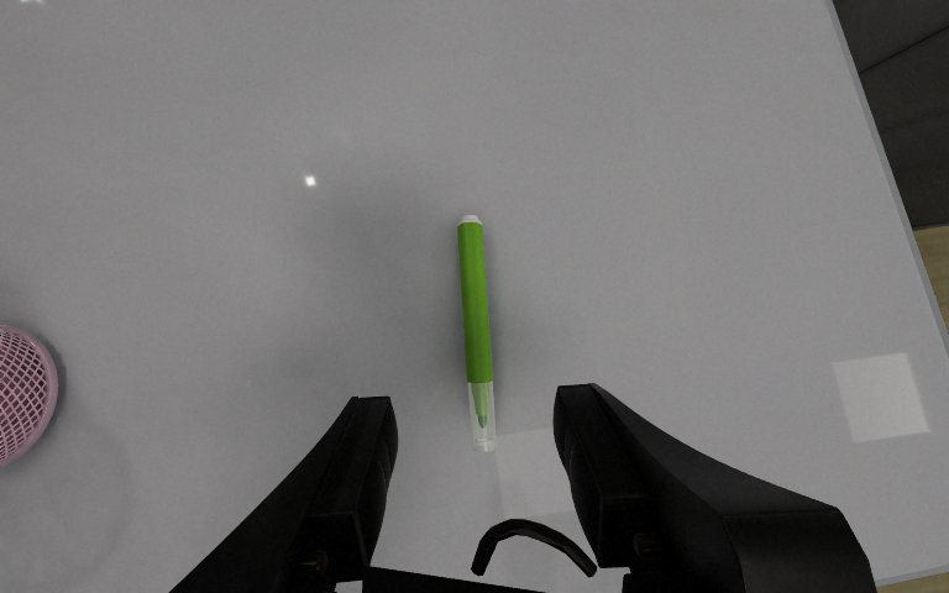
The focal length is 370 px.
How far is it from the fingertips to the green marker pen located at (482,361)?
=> 81mm.
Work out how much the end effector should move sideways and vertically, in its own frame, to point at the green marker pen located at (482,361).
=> Right by 6mm and down by 22mm.
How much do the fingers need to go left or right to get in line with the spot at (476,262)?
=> Right by 3mm.
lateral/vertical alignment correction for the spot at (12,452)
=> Left by 242mm and down by 66mm.
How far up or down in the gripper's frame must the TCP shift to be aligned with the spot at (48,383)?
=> Down by 35mm.
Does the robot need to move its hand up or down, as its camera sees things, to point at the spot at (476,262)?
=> Up.
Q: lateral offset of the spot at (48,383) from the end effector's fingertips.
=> Left by 229mm.
